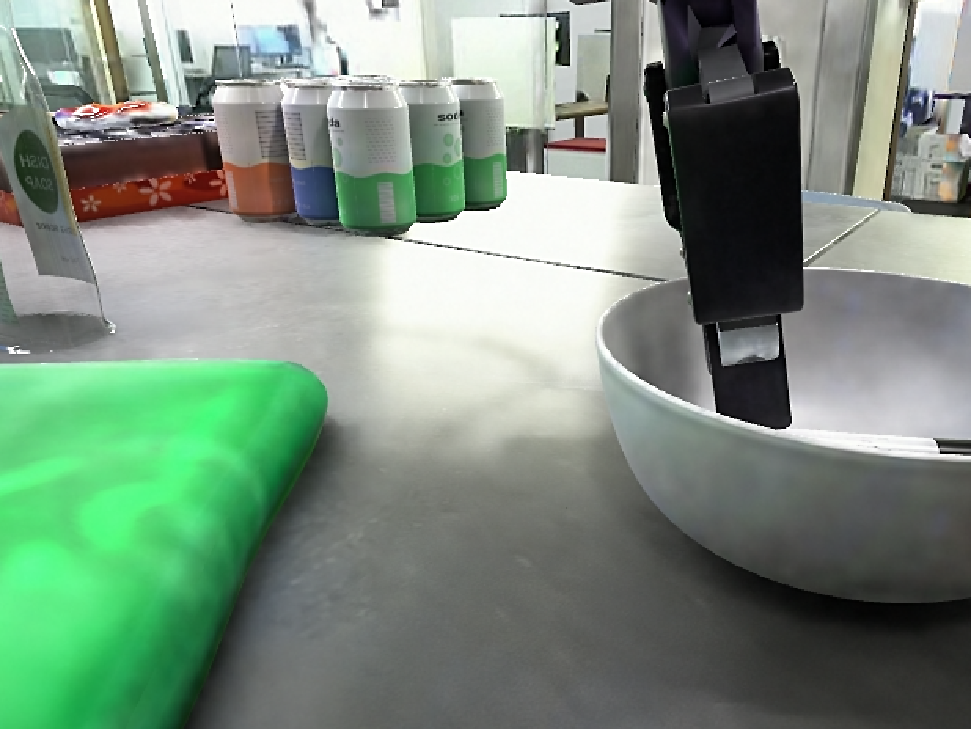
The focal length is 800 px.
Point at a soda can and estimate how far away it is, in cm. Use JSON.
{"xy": [365, 205], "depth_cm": 66.8}
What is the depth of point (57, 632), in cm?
18.9
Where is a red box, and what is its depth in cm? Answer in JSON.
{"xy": [131, 195], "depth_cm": 77.1}
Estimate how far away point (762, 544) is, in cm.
21.2
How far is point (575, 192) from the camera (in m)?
0.89
